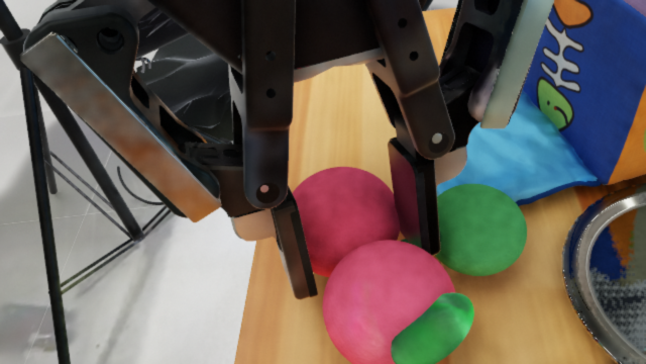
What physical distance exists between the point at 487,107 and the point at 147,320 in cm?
87.2

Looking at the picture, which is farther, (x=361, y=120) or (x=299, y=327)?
(x=361, y=120)

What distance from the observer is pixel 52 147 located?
51.77 inches

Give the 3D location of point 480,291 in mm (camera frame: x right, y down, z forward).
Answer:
(59, 41, 203)

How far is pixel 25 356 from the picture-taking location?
90.3 cm

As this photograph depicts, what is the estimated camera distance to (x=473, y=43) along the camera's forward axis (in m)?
0.17

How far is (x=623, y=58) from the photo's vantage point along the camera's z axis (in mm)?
190

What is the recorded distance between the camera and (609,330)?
0.18 meters

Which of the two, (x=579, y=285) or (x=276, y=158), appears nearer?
(x=276, y=158)

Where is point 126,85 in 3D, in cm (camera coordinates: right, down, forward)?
(-4.5, -2.2, 12.4)

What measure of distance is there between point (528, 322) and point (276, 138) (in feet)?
0.38

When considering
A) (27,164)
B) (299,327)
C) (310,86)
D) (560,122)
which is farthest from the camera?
(27,164)

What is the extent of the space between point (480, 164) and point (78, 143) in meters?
0.73

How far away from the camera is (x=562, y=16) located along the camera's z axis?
0.706 feet

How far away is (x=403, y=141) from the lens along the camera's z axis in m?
0.17

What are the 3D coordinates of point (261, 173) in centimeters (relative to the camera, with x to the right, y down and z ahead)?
(-1.6, -0.2, 14.5)

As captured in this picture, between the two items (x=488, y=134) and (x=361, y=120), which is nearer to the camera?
(x=488, y=134)

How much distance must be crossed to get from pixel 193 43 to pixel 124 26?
4.463 feet

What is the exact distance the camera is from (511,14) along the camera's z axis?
0.475 ft

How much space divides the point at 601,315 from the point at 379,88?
110mm

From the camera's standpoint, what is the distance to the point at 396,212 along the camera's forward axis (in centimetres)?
19.3

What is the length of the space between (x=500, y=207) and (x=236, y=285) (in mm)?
792

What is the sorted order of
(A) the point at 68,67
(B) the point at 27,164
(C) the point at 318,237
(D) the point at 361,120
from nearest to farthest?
(A) the point at 68,67
(C) the point at 318,237
(D) the point at 361,120
(B) the point at 27,164
